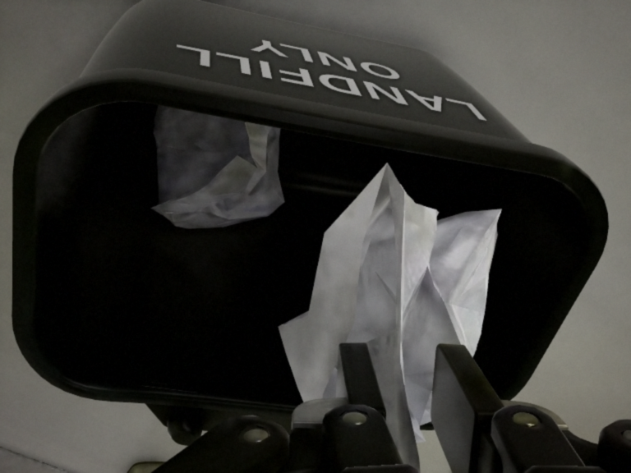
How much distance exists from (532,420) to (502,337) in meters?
0.153

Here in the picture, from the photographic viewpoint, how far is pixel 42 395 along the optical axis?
0.473 m

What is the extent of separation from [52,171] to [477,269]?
5.47 inches

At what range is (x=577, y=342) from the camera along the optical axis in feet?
1.608

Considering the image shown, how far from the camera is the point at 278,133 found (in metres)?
0.359

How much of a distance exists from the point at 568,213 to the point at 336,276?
4.30 inches

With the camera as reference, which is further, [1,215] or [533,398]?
[533,398]

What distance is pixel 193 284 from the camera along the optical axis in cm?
29.9

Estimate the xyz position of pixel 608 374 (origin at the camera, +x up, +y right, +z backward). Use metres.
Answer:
(-0.106, 0.225, -0.513)

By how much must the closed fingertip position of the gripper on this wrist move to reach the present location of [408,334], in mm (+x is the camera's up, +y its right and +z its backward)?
(7, 6, -27)

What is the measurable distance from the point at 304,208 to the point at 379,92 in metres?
0.141

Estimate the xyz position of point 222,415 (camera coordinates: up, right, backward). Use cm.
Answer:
(-7.0, -3.6, -26.1)

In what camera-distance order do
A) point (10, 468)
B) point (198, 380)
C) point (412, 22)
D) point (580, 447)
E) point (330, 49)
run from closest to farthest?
point (580, 447)
point (198, 380)
point (330, 49)
point (412, 22)
point (10, 468)

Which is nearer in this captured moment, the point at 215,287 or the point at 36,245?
the point at 36,245

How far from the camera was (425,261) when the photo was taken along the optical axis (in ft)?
0.600

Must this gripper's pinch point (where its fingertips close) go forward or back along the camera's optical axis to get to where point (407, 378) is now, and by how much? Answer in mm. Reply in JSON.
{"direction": "forward", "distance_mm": 32}

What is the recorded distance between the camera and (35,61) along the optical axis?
13.38 inches

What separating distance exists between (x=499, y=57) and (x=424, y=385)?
226 millimetres

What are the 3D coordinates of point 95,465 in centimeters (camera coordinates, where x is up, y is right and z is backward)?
(-17.8, -17.1, -52.1)

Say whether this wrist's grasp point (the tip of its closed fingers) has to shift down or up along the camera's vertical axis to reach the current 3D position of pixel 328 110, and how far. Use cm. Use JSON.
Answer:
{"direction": "up", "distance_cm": 7.3}

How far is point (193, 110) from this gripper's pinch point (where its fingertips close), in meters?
0.091

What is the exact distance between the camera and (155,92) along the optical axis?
0.594 feet

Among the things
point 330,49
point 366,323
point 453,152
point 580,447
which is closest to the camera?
point 580,447

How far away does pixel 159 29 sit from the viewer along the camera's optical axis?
0.245 meters

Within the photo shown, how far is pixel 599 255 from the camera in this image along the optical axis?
229 millimetres

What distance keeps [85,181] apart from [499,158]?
0.182m

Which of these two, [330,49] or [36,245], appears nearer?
[36,245]
